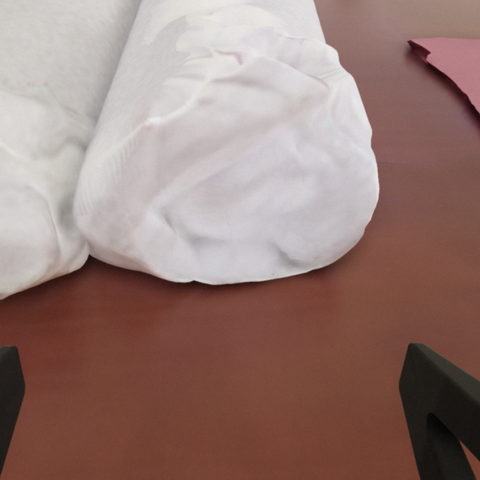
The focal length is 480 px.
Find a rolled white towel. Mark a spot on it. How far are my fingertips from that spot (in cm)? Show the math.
Where the fingertips would meet: at (214, 364), depth ≈ 11.1 cm
Rolled white towel: at (194, 113), depth ≈ 16.1 cm
Forward = object depth - fingertip depth = 16.1 - 11.1 = 5.0 cm
Right of the fingertips ≈ -0.9 cm
Down from the fingertips ≈ -6.7 cm
Distance = sqrt(forward^2 + right^2 + down^2) = sqrt(5.0^2 + (-0.9)^2 + (-6.7)^2) = 8.4 cm
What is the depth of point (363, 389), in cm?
19.8
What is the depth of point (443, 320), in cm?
22.5
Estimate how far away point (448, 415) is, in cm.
9.0
